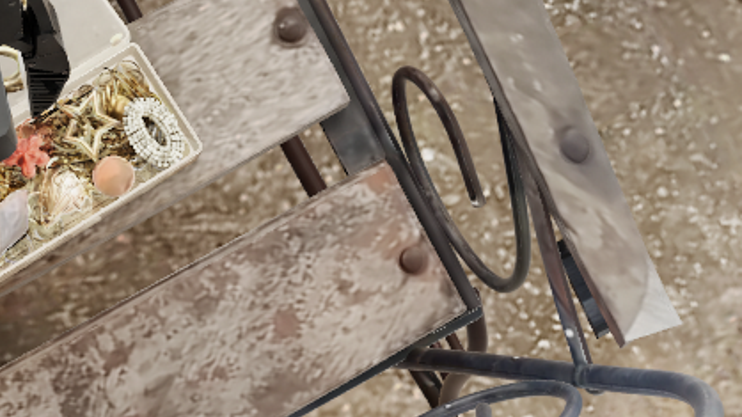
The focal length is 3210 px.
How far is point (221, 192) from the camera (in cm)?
222.7
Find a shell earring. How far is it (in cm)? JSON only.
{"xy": [75, 188], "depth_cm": 173.5}
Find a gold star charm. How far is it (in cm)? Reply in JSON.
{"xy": [78, 142], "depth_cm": 173.4}
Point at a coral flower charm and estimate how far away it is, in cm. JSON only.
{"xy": [25, 148], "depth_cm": 172.7}
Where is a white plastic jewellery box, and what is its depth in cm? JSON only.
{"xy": [78, 13], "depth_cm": 174.7}
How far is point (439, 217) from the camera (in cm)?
176.9
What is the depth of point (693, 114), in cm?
226.4
